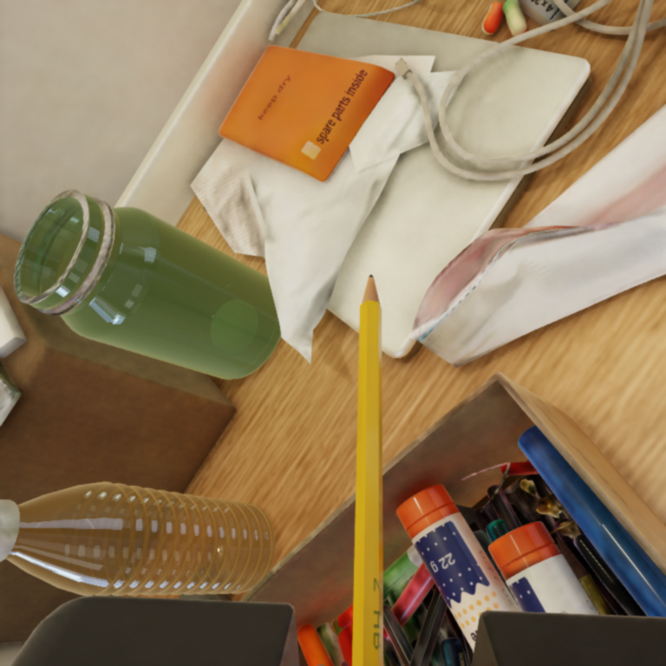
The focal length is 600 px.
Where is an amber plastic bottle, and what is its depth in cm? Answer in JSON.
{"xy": [196, 557], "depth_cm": 34.0}
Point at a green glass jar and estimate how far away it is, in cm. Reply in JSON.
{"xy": [143, 264], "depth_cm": 35.6}
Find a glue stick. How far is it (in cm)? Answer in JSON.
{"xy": [442, 535], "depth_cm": 25.3}
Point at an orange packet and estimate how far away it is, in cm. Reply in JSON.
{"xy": [276, 108], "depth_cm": 50.3}
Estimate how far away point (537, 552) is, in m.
0.233
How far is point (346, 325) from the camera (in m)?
0.425
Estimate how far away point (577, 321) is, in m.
0.329
